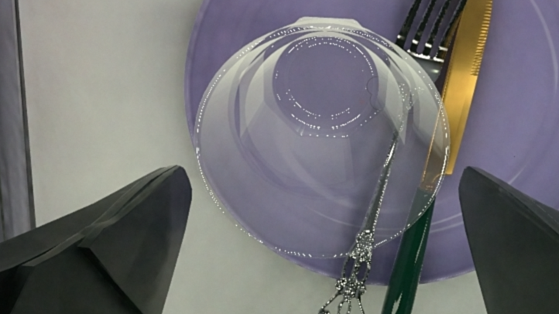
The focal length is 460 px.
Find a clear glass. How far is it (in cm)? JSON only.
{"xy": [290, 172], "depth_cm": 19.7}
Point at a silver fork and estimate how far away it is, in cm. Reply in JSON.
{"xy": [424, 61], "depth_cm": 22.8}
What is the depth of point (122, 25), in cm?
22.7
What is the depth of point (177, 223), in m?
0.139
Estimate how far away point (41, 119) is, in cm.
24.5
